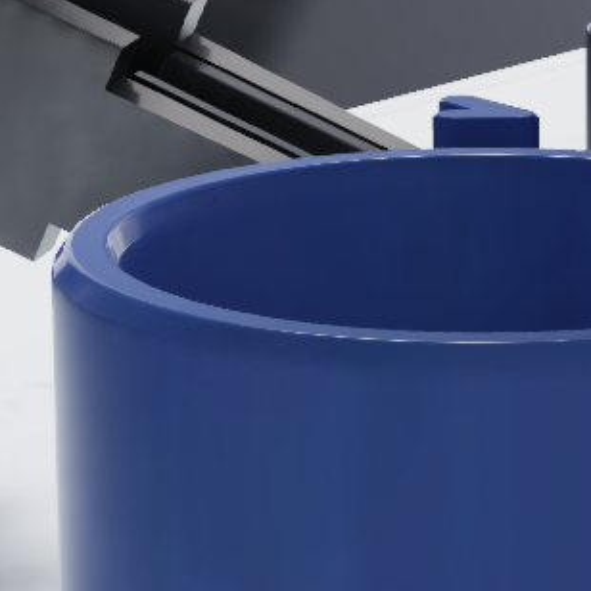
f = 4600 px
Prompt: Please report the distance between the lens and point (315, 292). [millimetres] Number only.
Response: 426

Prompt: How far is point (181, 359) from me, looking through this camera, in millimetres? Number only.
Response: 371

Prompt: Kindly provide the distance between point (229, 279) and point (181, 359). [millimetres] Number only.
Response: 50

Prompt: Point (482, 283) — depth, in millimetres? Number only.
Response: 429

